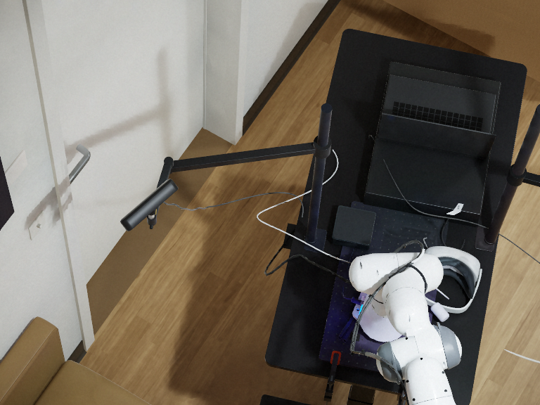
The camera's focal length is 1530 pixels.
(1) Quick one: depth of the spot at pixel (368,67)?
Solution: 4.93 m.
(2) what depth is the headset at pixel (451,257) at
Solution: 4.54 m.
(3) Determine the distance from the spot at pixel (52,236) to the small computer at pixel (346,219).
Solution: 0.89 m.
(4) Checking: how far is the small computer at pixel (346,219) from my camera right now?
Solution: 4.63 m.
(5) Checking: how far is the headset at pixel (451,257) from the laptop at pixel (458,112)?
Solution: 0.49 m.
